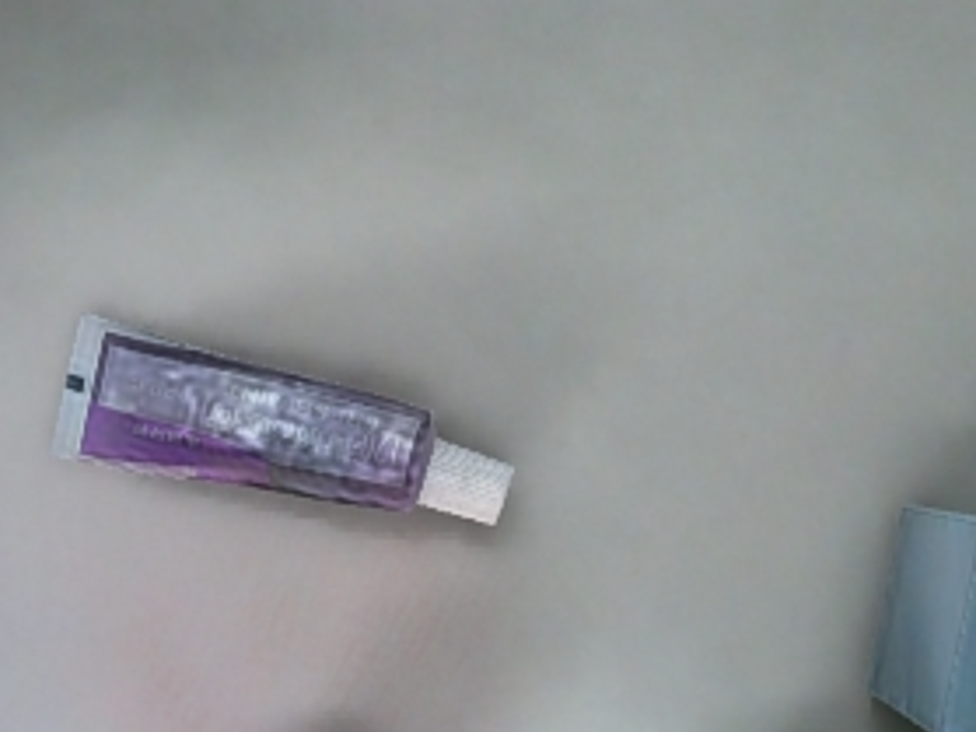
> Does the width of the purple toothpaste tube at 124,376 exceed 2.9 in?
no
